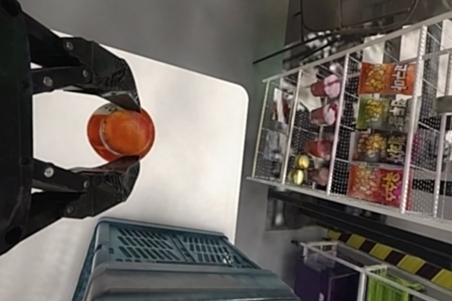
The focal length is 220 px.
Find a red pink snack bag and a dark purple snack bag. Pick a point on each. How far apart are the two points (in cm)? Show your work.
Red pink snack bag: at (389, 185), depth ≈ 94.1 cm
Dark purple snack bag: at (392, 145), depth ≈ 95.9 cm
Gap in the image plane ≈ 17.5 cm
Depth gap = 95.9 − 94.1 = 1.8 cm
Distance = √(gap in the image plane² + depth gap²) = √(17.5² + 1.8²) = 17.6 cm
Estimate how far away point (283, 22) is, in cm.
168.1
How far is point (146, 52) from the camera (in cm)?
122.8
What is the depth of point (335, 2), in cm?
139.4
